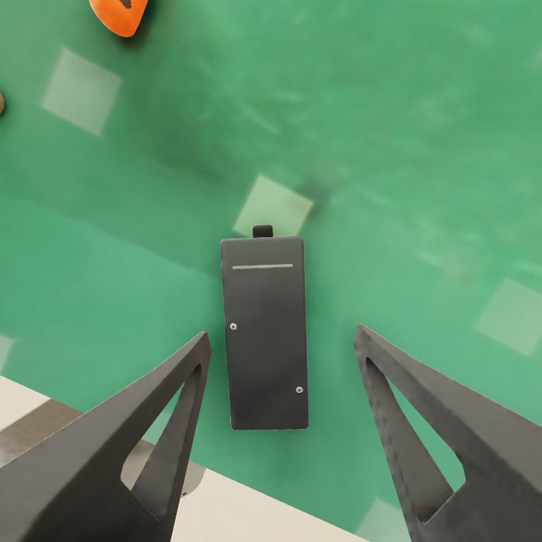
**Question:** Estimate the camera's range to point [313, 229]. (Unit: inches) Round it.
**Answer:** ~5 inches.

**Question:** If I drew a straight line from point [224, 429] to point [392, 19], how long would it be? (Unit: inches) Round it.
**Answer:** ~11 inches.

**Question:** So how far away from us is point [392, 19] in this picture? (Unit: inches) Round it.
**Answer:** ~5 inches.

**Question:** distance from camera to point [367, 53]? (Unit: inches) Round it.
**Answer:** ~5 inches.

**Question:** Please report the distance between the lens and point [217, 158]. (Unit: inches) Round it.
**Answer:** ~5 inches.

**Question:** Work out how far point [340, 268] is from the camera's viewpoint. (Unit: inches) Round it.
**Answer:** ~6 inches.

**Question:** At what distance from the camera does point [224, 429] appear? (Unit: inches) Round it.
**Answer:** ~6 inches.

